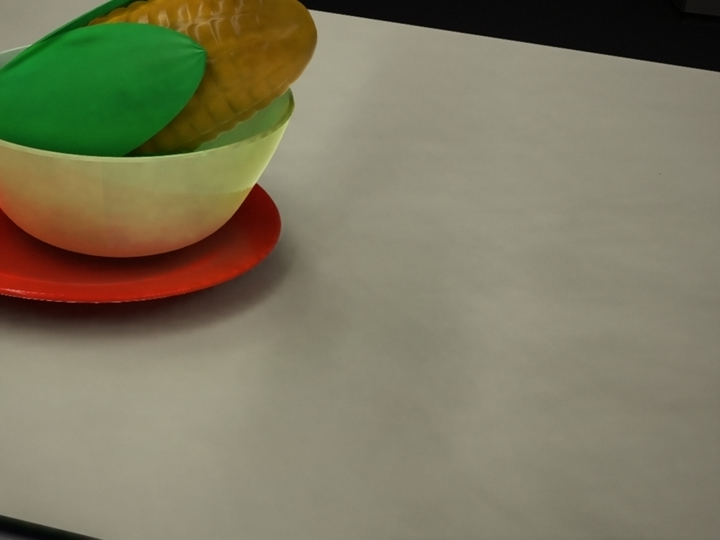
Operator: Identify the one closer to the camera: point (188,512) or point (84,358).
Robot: Point (188,512) is in front.
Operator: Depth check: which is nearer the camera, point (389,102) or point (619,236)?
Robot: Point (619,236) sits closer.
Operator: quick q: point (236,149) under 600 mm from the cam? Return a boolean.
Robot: true
